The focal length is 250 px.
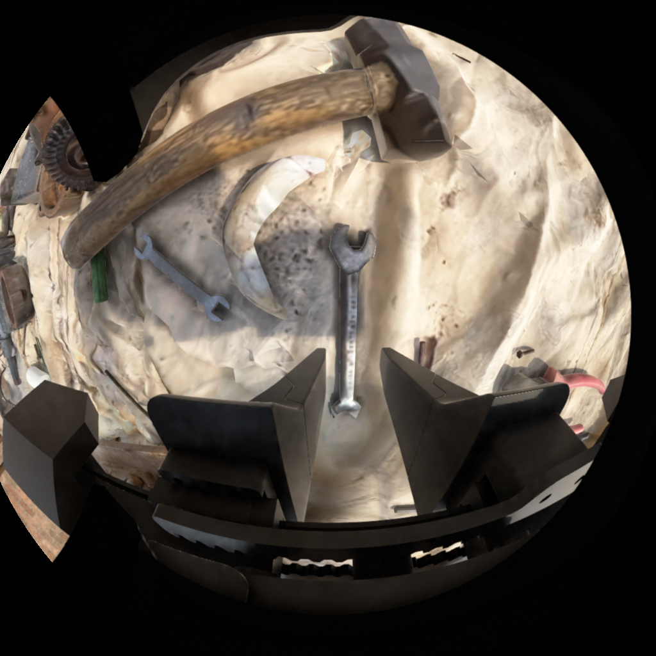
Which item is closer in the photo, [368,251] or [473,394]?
[473,394]

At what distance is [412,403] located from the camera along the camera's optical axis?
0.245 feet

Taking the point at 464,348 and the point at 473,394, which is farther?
the point at 464,348

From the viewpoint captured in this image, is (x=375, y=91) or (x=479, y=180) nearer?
(x=375, y=91)

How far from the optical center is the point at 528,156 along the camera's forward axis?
111mm

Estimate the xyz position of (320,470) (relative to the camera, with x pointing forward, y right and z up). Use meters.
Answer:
(0.195, -0.006, -0.125)

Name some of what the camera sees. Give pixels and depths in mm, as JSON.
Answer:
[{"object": "green-handled screwdriver", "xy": [98, 279], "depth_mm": 142}, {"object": "silver open-end wrench", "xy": [347, 280], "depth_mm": 140}, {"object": "off-white curved crescent", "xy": [247, 265], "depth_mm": 118}, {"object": "hammer", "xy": [410, 132], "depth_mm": 88}, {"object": "small wrench", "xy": [160, 263], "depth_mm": 131}]

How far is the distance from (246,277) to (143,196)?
0.09 m

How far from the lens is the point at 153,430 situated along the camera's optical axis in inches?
8.13

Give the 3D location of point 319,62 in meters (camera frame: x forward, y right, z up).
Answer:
(0.094, -0.005, 0.169)

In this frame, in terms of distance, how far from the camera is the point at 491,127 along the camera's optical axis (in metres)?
0.10

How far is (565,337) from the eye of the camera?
0.14 meters

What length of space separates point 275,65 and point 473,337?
0.22 metres

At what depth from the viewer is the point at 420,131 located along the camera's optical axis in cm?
8.7

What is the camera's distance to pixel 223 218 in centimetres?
13.0

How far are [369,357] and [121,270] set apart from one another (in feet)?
0.69

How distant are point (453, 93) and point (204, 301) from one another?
208 mm

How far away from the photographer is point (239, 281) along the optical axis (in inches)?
4.80
